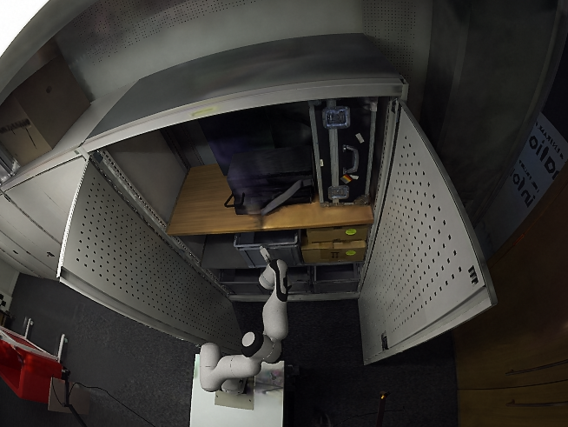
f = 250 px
The point at (188,225) sits 1.48 m from the camera.
The cardboard box at (326,255) sits 1.63 m from the camera.
The carton at (20,128) sits 0.83 m from the camera.
The black holdall at (269,172) sits 1.35 m from the camera.
